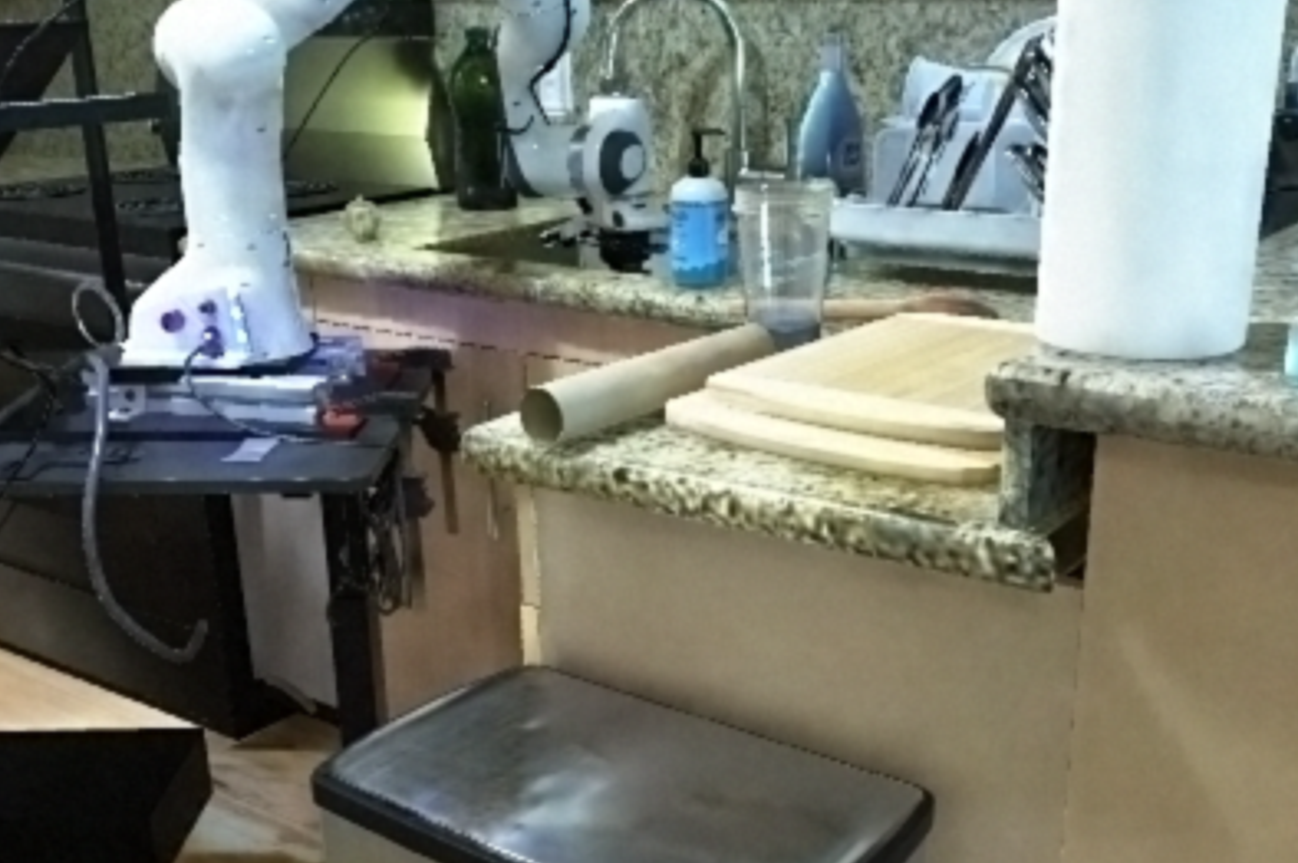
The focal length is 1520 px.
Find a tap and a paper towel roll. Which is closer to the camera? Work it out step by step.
Tap: at (736, 166), depth ~ 232.7 cm
Paper towel roll: at (1171, 67), depth ~ 90.3 cm
Depths: 90.3 < 232.7
Closer: paper towel roll
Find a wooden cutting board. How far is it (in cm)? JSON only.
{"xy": [960, 466], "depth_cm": 109.8}
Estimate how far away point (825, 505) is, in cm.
108.1
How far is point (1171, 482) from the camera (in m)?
0.963
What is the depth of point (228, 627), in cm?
252.6
